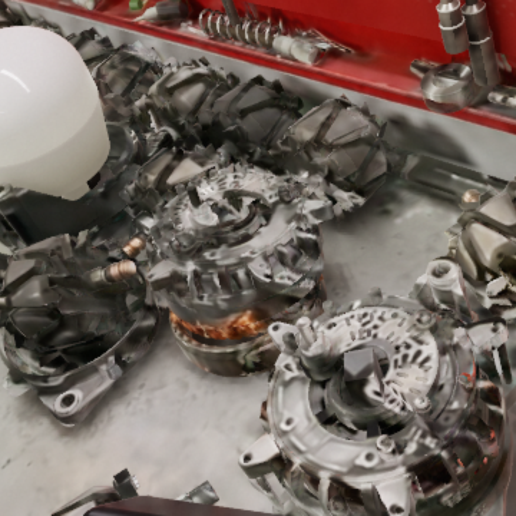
**Question:** the alternator near [232, 209], width
Measure in inches.
**Answer:** Approx. 5.1 inches

**Question:** I'd like the distance from the camera to the dark machine component near [73, 280]. Measure in inches.
**Answer:** Approx. 24.9 inches

**Question:** I'd like the distance from the camera to the alternator near [232, 209]. Measure in inches.
**Answer:** Approx. 24.8 inches

**Question:** What is the true 3D distance from the alternator near [232, 209] to the dark machine component near [73, 280] in inches?
**Answer:** Approx. 5.2 inches

